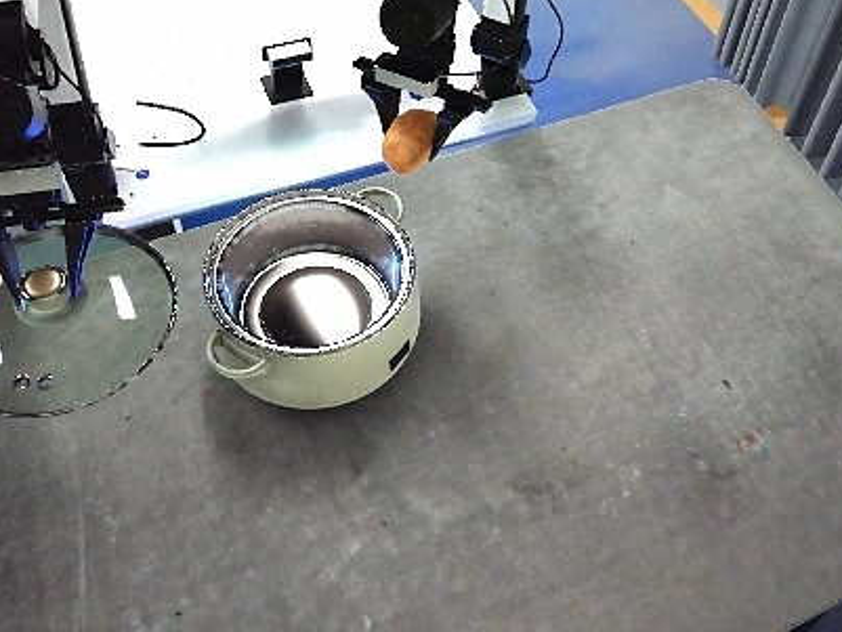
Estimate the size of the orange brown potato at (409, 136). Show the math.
Physical span ≈ 7.7 cm
Edge pixels: (409, 109), (409, 173)
Span in the image = 173 - 109 = 64 px
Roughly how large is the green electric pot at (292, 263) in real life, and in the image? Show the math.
Physical span ≈ 26.8 cm
Edge pixels: (304, 189), (317, 409)
Span in the image = √((317 - 304)² + (409 - 189)²) = 220 px
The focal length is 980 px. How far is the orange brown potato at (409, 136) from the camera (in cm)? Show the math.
Depth = focal length × physical span / span in the image = 980 × 7.7 / 64 = 117.9 cm
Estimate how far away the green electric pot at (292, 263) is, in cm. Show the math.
Depth = focal length × physical span / span in the image = 980 × 26.8 / 220 = 119.4 cm
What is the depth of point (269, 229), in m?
1.187
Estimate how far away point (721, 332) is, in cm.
128.2
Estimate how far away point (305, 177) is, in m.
1.378
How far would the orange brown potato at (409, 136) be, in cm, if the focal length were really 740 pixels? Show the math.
Depth = focal length × physical span / span in the image = 740 × 7.7 / 64 = 89.0 cm
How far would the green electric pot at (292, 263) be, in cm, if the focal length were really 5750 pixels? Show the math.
Depth = focal length × physical span / span in the image = 5750 × 26.8 / 220 = 700.5 cm
